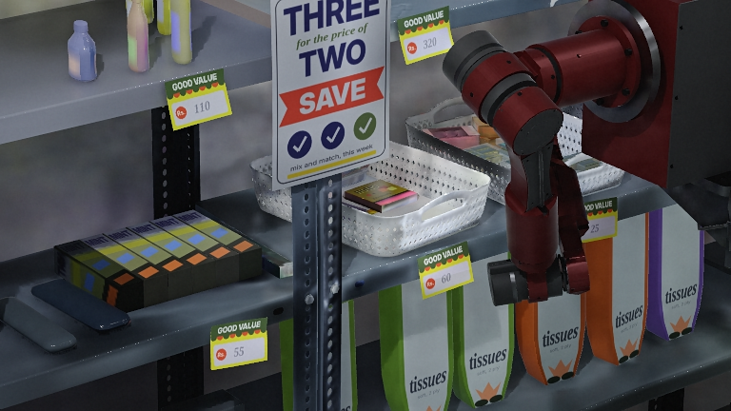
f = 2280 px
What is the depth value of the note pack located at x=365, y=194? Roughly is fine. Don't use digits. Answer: Three hundred sixty-nine centimetres.
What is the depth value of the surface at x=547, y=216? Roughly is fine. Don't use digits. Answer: Three hundred sixteen centimetres.
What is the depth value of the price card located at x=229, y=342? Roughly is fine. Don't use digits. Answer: Three hundred thirty-one centimetres.
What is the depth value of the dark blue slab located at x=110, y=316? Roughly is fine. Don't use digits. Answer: Three hundred twenty-four centimetres.
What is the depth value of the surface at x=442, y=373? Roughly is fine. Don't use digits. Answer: Three hundred seventy-five centimetres.
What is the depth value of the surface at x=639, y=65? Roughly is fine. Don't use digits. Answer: Three hundred twelve centimetres.
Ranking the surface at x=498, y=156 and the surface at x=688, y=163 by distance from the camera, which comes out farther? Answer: The surface at x=498, y=156.
